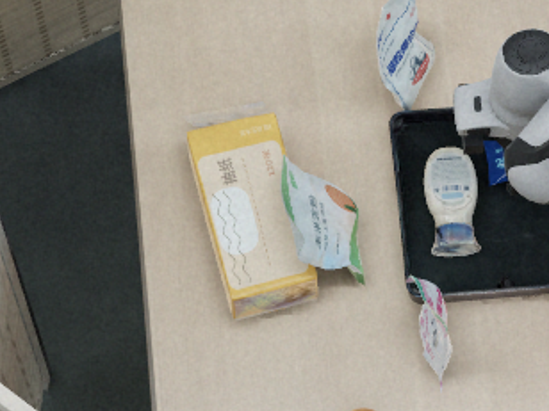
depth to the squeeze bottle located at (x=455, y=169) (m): 3.59
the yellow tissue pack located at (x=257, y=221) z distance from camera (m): 3.53
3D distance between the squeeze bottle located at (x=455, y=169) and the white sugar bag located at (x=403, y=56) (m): 0.17
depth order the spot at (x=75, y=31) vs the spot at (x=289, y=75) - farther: spot at (x=75, y=31)
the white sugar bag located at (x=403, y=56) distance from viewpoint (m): 3.61
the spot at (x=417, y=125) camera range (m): 3.66
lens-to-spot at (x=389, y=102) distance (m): 3.68
